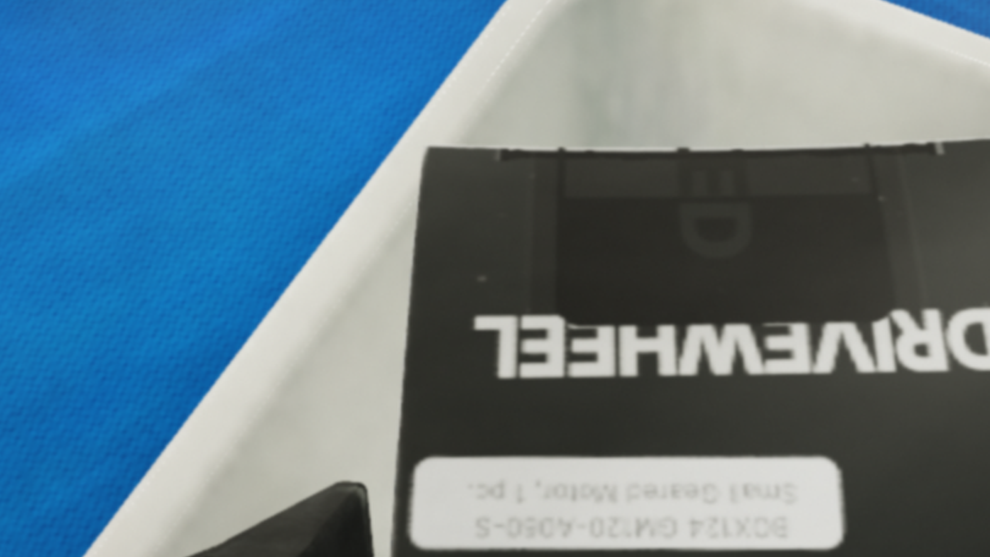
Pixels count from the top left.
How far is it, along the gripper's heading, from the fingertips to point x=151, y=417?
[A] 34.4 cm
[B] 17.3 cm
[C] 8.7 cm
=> C
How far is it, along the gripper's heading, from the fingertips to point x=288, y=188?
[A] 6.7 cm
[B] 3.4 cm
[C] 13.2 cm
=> C
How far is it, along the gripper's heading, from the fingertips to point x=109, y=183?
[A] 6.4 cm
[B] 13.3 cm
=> B
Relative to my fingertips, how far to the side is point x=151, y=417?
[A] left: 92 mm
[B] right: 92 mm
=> A
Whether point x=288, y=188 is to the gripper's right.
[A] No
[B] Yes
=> A
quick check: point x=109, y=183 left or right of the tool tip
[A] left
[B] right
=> A
